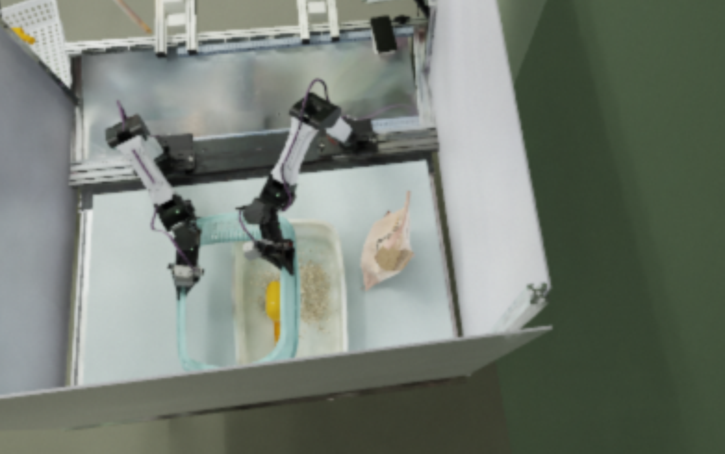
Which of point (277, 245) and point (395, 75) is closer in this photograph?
point (277, 245)

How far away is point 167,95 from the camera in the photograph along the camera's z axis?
202.8 centimetres

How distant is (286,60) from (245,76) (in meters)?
0.157

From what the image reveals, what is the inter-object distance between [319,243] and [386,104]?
555mm

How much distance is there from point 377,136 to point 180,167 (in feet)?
2.171

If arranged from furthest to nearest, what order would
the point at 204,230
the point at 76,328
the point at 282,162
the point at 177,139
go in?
the point at 177,139 → the point at 76,328 → the point at 204,230 → the point at 282,162

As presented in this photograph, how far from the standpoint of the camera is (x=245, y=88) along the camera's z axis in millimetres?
2026

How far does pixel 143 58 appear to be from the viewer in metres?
2.081

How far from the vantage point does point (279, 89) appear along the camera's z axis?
2018 millimetres

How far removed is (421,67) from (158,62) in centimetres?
94.2

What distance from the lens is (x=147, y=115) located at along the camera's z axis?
200.5cm

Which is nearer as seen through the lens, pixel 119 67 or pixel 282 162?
pixel 282 162

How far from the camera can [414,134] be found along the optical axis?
1940 millimetres

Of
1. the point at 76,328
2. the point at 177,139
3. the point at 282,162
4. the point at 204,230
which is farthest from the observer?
the point at 177,139

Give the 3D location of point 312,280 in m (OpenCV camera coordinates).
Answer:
(-0.156, 0.168, 1.782)

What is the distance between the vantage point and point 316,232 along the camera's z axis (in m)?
1.801

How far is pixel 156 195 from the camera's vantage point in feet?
4.944

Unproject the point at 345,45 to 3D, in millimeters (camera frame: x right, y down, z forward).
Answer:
(-60, -664, 2068)

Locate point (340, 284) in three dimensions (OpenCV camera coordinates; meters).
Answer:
(-0.069, 0.179, 1.768)

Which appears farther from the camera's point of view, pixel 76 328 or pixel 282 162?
pixel 76 328

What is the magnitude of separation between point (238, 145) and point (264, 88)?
0.781ft

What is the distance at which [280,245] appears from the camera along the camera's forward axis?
1.602m

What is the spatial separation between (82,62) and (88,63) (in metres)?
0.022
